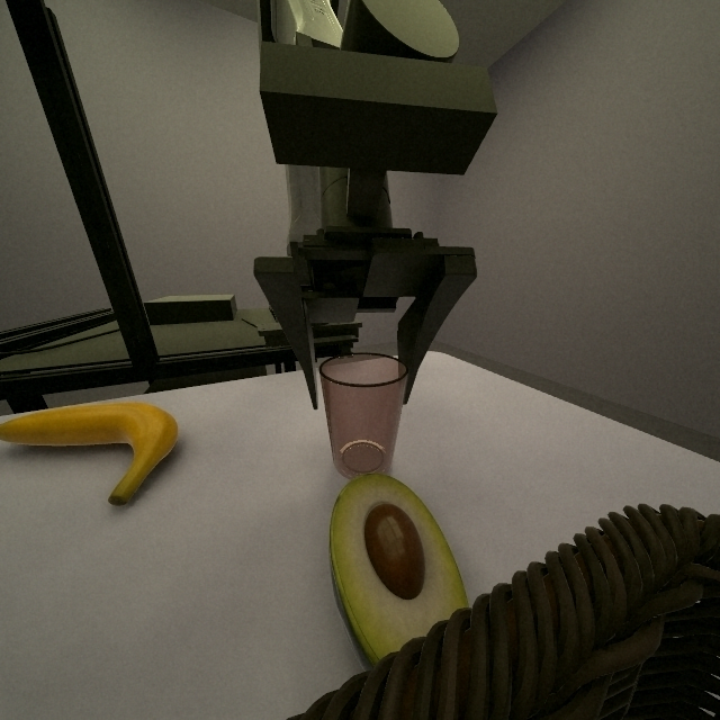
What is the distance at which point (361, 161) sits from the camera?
0.11m

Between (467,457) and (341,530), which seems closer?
(341,530)

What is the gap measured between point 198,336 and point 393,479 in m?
0.63

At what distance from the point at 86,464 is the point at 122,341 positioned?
477mm

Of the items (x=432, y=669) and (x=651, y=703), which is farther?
(x=651, y=703)

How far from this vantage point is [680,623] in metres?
0.06

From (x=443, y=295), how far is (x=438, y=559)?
142mm

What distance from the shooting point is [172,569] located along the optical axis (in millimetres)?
137

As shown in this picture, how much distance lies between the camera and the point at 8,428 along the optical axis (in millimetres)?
217

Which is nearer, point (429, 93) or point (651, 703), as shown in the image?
point (651, 703)

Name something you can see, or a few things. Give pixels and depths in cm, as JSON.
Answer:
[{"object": "yellow banana", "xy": [152, 431], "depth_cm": 20.7}, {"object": "clear pinkish cup", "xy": [368, 439], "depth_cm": 17.2}]

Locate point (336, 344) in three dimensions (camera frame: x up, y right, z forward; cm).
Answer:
(2.9, -4.4, 45.2)

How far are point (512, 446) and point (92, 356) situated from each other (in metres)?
0.70

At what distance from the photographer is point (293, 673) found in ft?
0.33

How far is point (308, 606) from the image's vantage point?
12.2 cm

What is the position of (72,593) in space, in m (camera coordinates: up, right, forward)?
(-0.126, -0.155, 0.127)

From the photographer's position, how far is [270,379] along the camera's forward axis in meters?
0.39

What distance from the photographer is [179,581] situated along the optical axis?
132 mm
